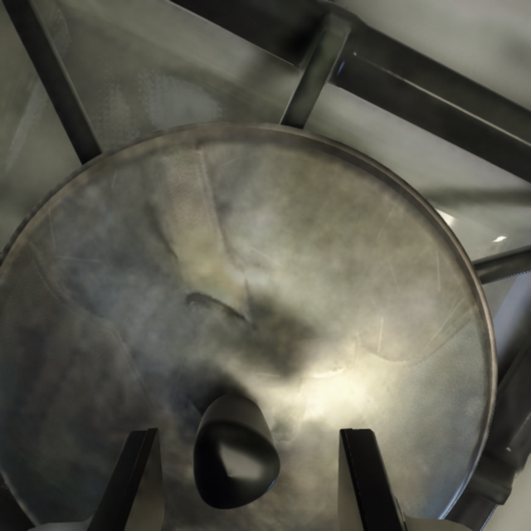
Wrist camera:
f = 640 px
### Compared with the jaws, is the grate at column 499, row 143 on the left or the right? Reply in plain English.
With respect to the fingers, the grate at column 499, row 143 is located on the right.

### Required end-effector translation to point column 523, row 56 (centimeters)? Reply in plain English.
The TCP reaches point column 523, row 56 after a tool-frame translation of 8.7 cm to the right, 8.8 cm up and 10.0 cm forward.

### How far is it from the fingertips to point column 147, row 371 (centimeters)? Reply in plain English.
The distance from the fingertips to point column 147, row 371 is 5.3 cm.

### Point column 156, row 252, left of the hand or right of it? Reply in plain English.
With respect to the fingers, point column 156, row 252 is located on the left.

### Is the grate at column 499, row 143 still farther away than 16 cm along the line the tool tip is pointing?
no

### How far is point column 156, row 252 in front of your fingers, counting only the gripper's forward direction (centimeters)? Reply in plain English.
Along the tool axis, point column 156, row 252 sits beyond the tool tip by 4.9 cm.

